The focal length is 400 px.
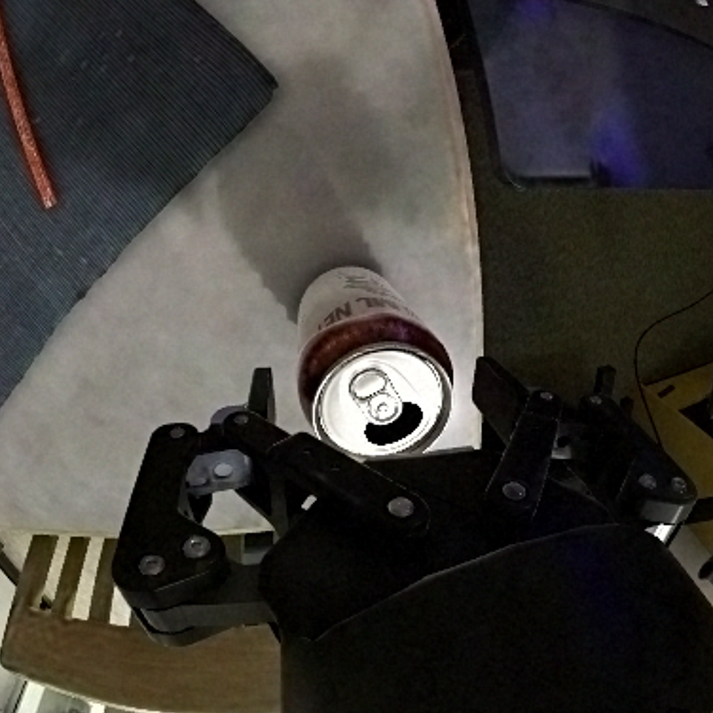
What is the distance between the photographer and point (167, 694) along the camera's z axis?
0.27 metres

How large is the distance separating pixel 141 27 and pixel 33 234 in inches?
6.29

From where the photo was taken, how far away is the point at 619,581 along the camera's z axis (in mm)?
33

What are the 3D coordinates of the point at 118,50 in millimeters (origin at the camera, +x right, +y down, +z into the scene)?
(-143, -195, 162)

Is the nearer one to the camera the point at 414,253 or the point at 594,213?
the point at 414,253

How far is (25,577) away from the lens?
1.111 ft

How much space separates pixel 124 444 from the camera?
0.907 feet

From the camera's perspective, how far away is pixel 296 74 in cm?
19.2

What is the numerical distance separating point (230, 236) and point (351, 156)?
90 mm

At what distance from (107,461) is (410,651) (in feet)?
1.10

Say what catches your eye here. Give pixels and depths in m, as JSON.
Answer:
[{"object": "orange straw", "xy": [2, 50], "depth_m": 0.131}]

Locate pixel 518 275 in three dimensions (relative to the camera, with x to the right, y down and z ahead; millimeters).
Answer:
(473, -228, 1066)

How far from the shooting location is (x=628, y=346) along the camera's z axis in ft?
4.03

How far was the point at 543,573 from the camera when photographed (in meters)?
0.04

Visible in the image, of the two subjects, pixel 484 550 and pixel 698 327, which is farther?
pixel 698 327

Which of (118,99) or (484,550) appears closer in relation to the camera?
(484,550)

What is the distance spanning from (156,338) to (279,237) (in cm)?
11.0

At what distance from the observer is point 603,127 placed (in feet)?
0.80
